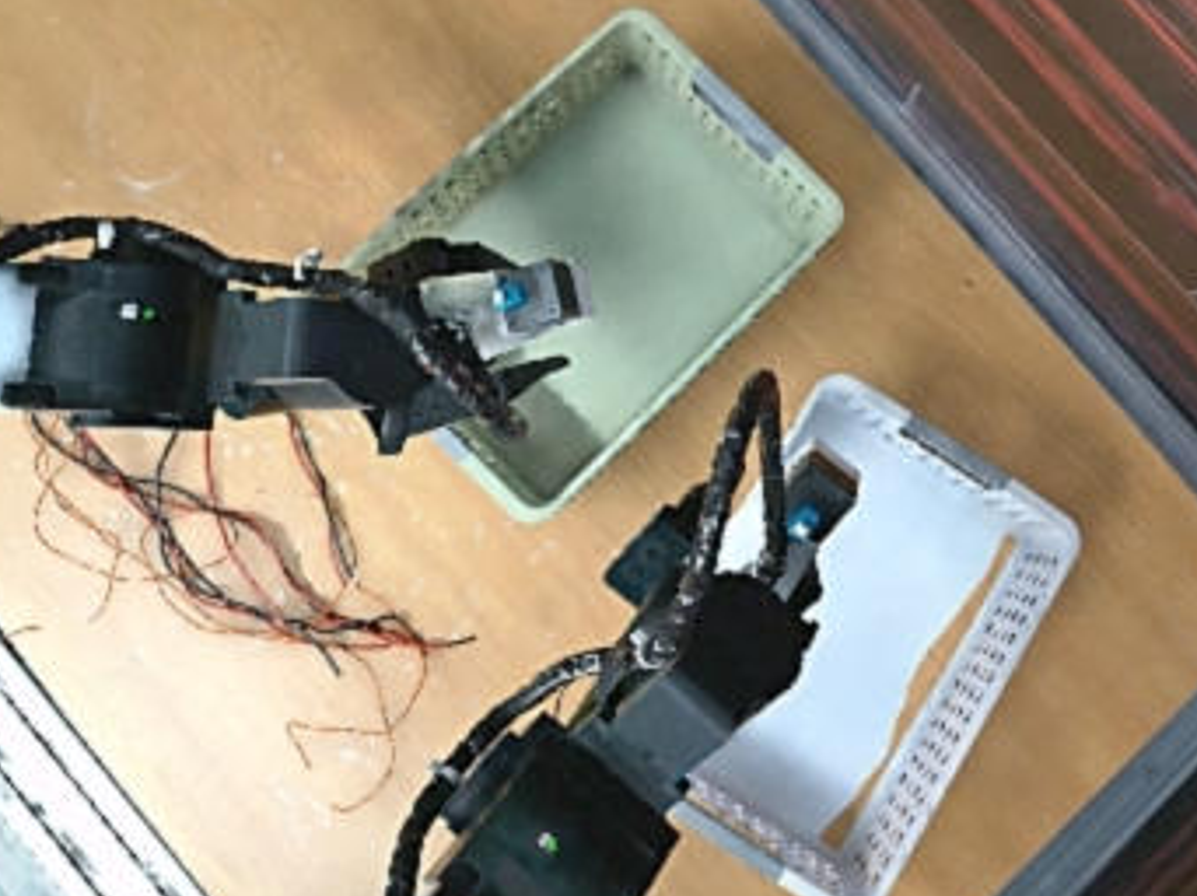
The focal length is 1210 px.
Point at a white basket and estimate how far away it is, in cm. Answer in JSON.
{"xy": [904, 593], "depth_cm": 87.9}
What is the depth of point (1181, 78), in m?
0.610
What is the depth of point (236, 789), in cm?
81.6
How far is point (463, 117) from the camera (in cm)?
91.0
